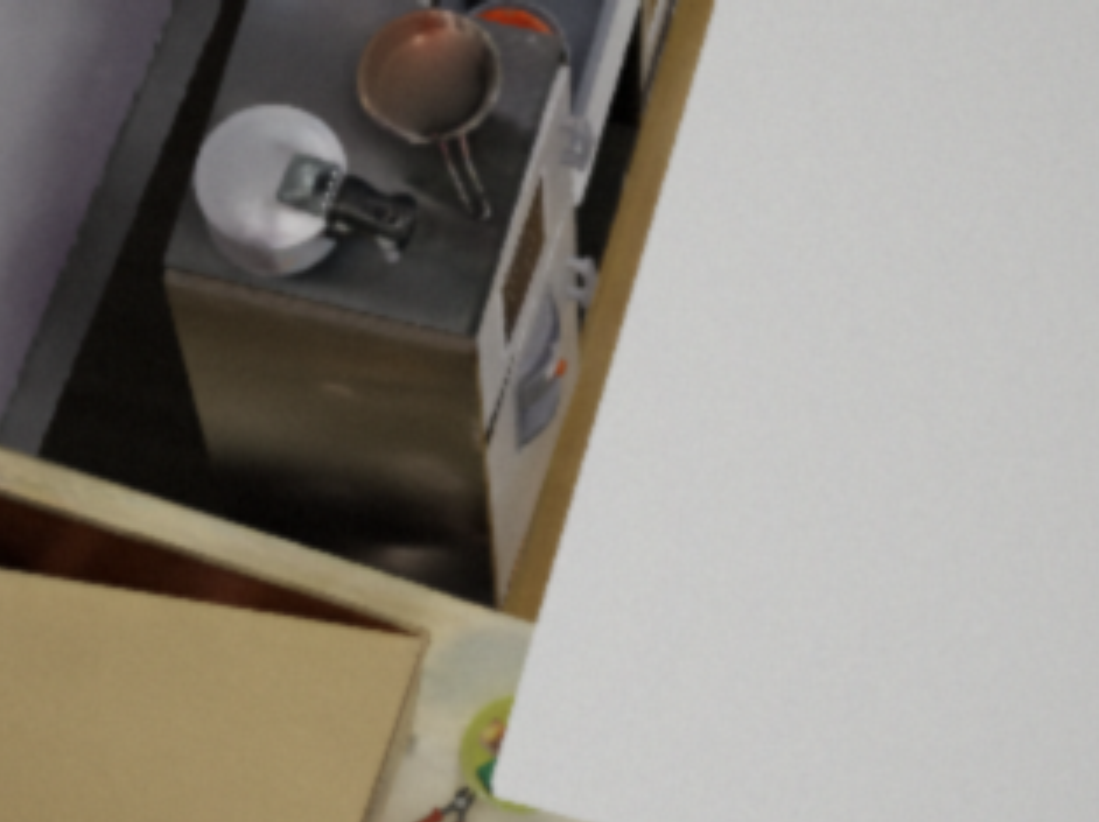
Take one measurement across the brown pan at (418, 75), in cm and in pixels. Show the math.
Real size ≈ 11.2 cm
Edges: (413, 142), (500, 56)
Size in pixels = √((500 - 413)² + (142 - 56)²) = 122 px
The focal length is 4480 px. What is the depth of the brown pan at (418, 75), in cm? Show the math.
Depth = focal length × real size / size in pixels = 4480 × 11.2 / 122 = 411.3 cm
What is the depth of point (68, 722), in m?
4.05
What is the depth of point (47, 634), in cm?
408.3
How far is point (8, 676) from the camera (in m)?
4.07
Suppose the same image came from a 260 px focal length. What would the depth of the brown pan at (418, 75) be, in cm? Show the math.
Depth = focal length × real size / size in pixels = 260 × 11.2 / 122 = 23.9 cm
